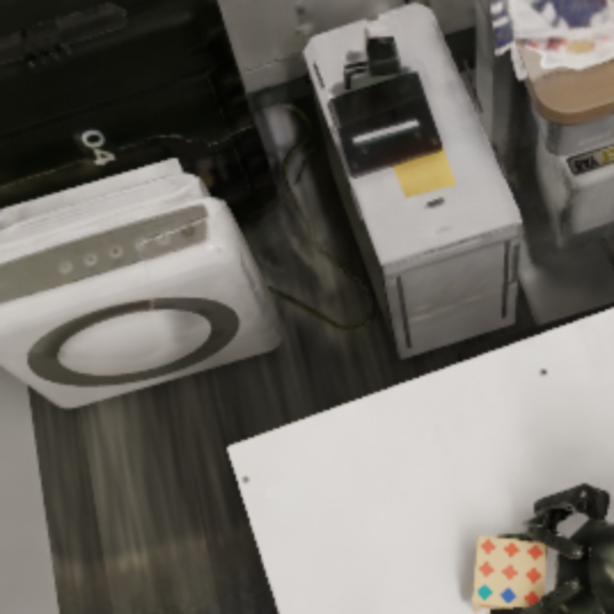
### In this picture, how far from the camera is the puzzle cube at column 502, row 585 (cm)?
96.4 cm.

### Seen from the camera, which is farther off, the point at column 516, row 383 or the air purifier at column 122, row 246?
The air purifier at column 122, row 246.

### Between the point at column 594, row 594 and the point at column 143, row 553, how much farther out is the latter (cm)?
106.3 cm.

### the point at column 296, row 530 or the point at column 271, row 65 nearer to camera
The point at column 296, row 530.

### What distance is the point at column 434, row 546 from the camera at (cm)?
104.2 cm.

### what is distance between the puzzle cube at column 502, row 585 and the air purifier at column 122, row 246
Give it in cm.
83.4 cm.

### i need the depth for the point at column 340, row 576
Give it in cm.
104.3 cm.

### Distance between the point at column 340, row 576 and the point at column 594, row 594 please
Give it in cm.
25.2 cm.

